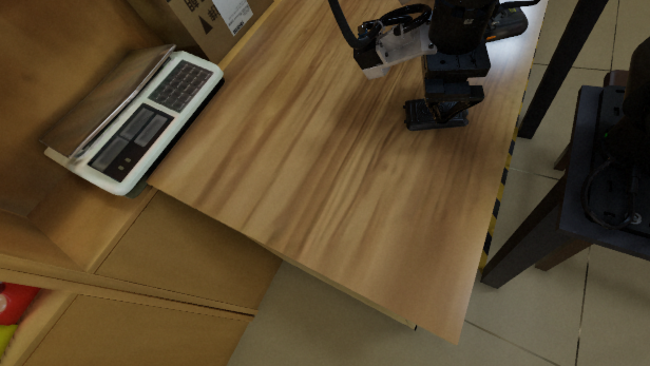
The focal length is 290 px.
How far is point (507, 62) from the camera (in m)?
0.46
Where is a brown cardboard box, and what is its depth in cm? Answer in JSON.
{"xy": [195, 2], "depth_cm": 68.4}
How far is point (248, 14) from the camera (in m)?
0.82
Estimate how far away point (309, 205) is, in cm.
42.1
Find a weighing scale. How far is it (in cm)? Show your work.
Location: (69, 141)
Opposite edges: (54, 149), (162, 45)
Span in the image = sqrt((162 - 54)**2 + (149 - 45)**2) = 150 px
Physical span ~ 30.8 cm
Distance from the camera = focal length * physical span / span in the image = 290 * 30.8 / 150 = 59.5 cm
